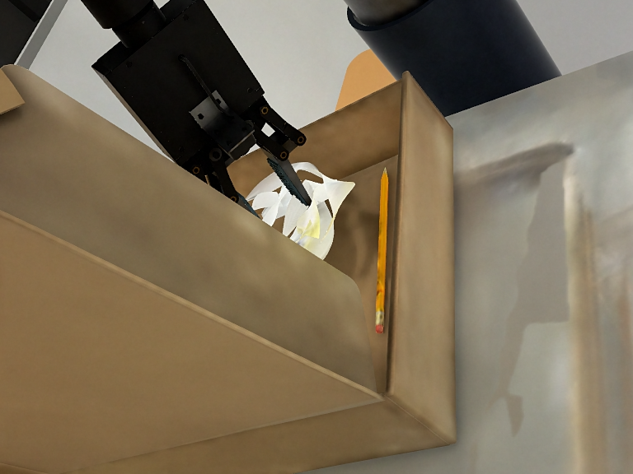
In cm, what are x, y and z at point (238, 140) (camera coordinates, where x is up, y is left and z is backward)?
(7.4, 6.0, -57.6)

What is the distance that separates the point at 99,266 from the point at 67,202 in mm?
31

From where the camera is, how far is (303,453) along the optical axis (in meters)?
0.575

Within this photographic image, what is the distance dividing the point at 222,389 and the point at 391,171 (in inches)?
13.56

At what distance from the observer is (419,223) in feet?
1.944

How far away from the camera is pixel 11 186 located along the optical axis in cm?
30.9

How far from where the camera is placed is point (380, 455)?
563 mm

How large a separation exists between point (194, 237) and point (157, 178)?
0.036 meters

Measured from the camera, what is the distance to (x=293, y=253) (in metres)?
0.459

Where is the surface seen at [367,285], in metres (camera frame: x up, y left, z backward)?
(-0.043, -0.046, -0.676)

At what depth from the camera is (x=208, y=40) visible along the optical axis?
0.567 m

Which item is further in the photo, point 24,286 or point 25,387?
point 25,387

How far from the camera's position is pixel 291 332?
1.417 feet

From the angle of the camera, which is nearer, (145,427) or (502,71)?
(145,427)

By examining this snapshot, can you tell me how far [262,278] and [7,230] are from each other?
0.154 metres

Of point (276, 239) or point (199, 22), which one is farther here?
point (199, 22)

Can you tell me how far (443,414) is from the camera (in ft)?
1.734

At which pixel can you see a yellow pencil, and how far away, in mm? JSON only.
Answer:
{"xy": [383, 220], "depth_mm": 701}
